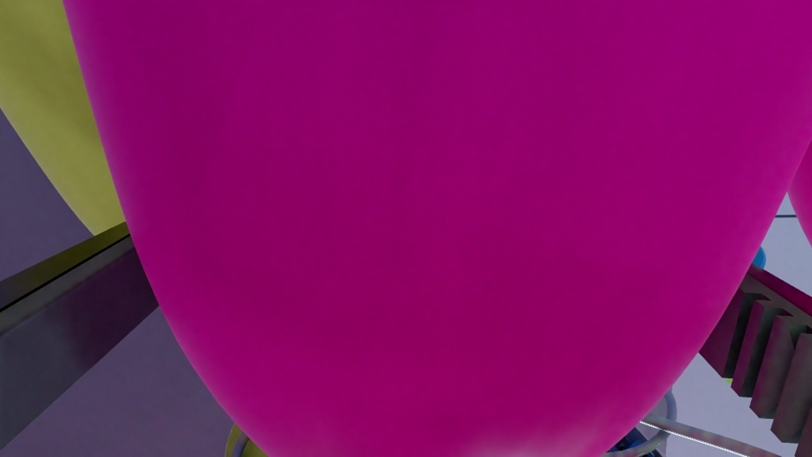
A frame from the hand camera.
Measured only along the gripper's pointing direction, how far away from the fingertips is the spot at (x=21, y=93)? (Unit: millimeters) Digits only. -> 28
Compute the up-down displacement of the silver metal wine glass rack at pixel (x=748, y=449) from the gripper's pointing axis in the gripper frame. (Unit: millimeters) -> down by 74
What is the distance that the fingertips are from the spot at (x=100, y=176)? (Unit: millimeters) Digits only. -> 74
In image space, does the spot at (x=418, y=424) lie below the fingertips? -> yes
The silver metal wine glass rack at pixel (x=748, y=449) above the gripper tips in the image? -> no
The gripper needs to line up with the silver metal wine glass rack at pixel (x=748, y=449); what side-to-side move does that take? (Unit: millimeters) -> right by 92
